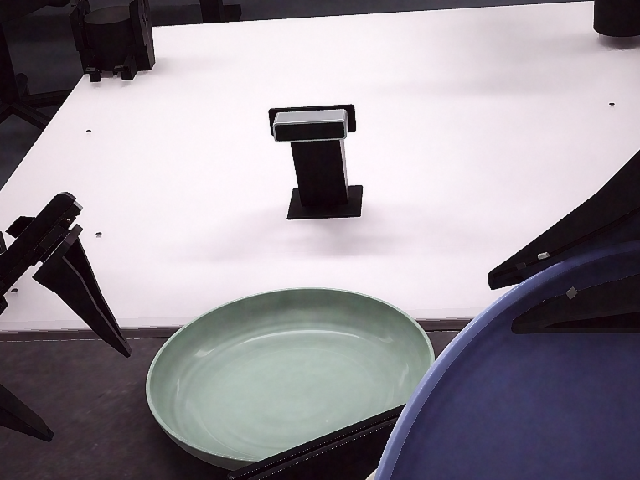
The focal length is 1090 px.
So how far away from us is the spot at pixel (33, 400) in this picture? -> 77.5 centimetres
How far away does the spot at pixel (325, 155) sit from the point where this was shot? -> 93.4 centimetres
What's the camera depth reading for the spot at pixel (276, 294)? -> 81.5 centimetres
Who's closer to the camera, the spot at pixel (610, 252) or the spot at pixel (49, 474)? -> The spot at pixel (610, 252)
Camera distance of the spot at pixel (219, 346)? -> 79.7 centimetres
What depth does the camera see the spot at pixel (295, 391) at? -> 75.0 centimetres
